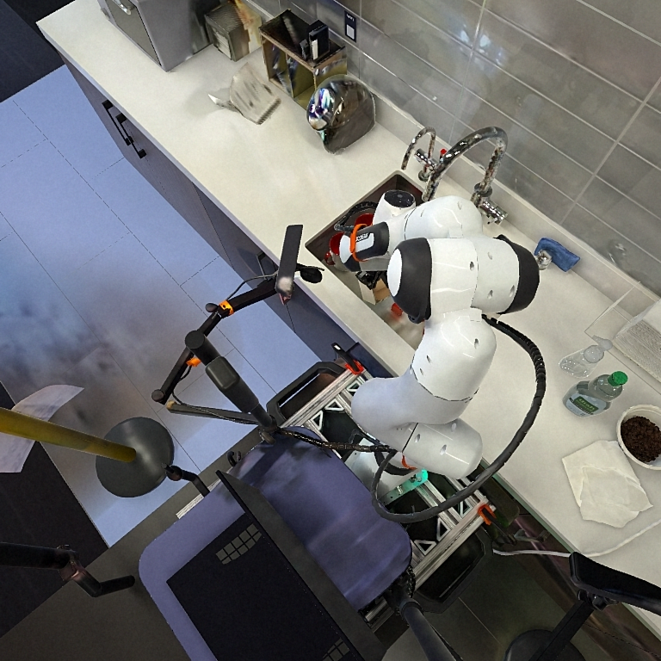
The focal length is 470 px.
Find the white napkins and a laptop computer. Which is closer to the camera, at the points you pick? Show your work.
White napkins: at (611, 491), depth ≈ 112.8 cm
Laptop computer: at (245, 567), depth ≈ 93.2 cm
Comparison: 93.2 < 112.8
Answer: laptop computer
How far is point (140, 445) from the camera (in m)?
2.04
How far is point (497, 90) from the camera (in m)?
1.16
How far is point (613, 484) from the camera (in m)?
1.13
